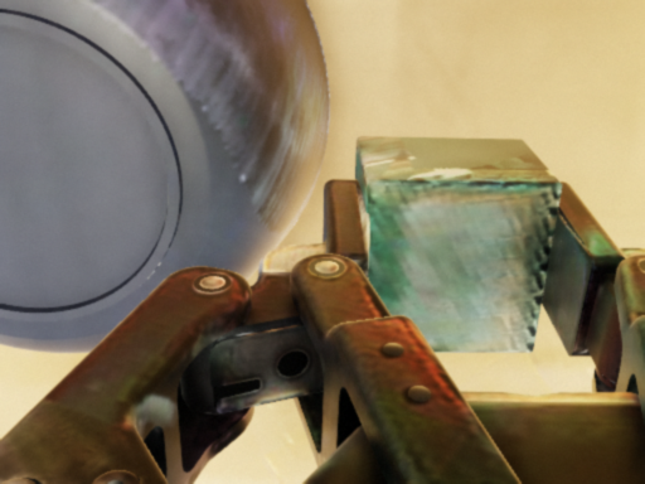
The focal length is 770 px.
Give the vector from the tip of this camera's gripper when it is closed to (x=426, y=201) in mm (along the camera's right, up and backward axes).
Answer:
(-7, 3, 24)

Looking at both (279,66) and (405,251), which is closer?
(405,251)

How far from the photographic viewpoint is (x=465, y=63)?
25.7 cm

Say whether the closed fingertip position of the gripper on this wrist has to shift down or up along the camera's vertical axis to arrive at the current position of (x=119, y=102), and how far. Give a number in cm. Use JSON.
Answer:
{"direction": "up", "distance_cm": 3.1}

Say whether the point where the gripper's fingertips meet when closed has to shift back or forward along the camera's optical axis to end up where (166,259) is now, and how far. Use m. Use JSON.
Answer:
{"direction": "forward", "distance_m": 0.048}

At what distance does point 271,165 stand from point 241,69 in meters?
0.029

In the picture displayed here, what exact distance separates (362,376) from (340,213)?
59mm

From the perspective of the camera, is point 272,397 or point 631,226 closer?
point 272,397

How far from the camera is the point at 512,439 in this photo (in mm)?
93

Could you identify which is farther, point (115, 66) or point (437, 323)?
point (115, 66)

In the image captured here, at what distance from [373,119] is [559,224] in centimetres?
12.6

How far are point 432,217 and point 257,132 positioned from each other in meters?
0.079

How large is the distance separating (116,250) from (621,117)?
0.567 feet

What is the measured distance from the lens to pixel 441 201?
0.148 meters

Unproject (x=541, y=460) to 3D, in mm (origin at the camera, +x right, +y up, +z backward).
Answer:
(25, -25, -90)

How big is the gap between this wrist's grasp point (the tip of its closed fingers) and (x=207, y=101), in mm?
72

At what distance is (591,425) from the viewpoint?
0.096 m

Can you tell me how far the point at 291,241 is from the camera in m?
0.290

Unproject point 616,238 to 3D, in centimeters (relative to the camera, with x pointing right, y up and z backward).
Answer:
(10.9, 0.1, -28.5)

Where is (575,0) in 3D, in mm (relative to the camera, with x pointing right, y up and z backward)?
(81, 77, -246)

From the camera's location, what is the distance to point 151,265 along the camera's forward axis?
22.0cm

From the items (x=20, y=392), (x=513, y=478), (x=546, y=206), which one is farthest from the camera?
(x=20, y=392)

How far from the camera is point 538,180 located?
0.487 ft

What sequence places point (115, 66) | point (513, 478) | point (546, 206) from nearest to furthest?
point (513, 478), point (546, 206), point (115, 66)

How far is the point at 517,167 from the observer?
15.5 cm

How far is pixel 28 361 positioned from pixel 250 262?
0.439 feet

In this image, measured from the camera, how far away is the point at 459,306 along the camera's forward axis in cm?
16.0
